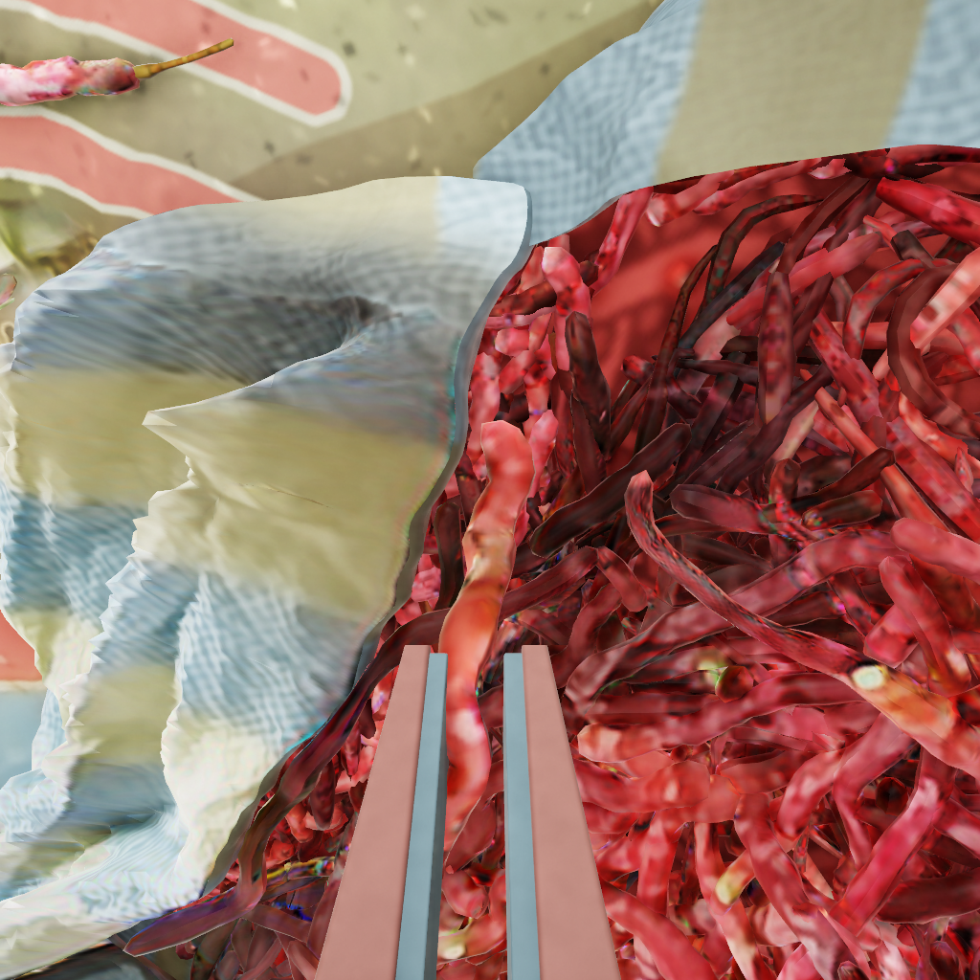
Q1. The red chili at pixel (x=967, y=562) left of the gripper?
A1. no

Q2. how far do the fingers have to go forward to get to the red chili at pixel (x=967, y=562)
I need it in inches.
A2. Around 2.2 in forward.

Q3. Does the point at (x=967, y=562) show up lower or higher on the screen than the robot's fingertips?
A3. The point at (x=967, y=562) is higher in the picture.

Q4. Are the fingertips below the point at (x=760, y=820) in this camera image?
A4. No.

